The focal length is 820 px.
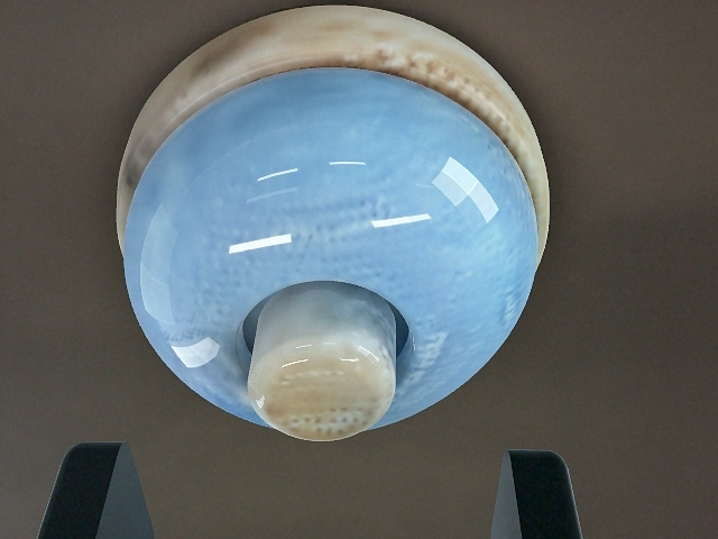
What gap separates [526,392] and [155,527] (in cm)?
9.4

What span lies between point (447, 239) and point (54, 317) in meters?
0.084

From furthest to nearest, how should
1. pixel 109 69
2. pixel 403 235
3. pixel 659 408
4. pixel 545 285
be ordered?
pixel 659 408, pixel 545 285, pixel 109 69, pixel 403 235

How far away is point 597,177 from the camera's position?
131 mm

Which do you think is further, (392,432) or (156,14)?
(392,432)

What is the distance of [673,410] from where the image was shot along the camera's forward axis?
0.166m

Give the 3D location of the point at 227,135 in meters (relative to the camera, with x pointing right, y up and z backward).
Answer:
(-0.016, 0.016, -0.100)

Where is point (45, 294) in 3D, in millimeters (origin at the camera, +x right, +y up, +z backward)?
(-56, -5, -147)

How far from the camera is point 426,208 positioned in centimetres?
9.9

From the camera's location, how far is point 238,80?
106mm

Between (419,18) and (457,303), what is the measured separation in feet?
0.134

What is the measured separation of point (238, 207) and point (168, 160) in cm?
1.4

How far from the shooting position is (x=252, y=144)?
9.8 cm

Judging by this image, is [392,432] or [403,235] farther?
[392,432]

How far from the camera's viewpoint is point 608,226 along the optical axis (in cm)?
13.7

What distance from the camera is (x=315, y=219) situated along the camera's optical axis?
3.80 inches

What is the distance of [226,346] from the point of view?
106 millimetres

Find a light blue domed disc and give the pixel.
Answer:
(306, 247)
